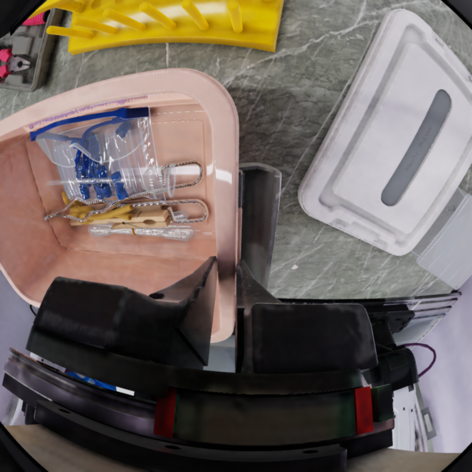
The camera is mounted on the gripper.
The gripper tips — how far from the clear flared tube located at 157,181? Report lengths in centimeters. The distance from the fingertips to the clear flared tube located at 157,181 is 12.4 centimetres.
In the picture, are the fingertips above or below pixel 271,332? The fingertips appear above pixel 271,332 in the picture.
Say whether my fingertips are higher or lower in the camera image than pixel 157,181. The fingertips are lower in the camera image.
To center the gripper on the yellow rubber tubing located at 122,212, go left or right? The lateral correction needed for the yellow rubber tubing located at 122,212 is to the left.
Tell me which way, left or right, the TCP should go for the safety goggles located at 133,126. For alignment with the safety goggles located at 133,126, the direction of travel is left.
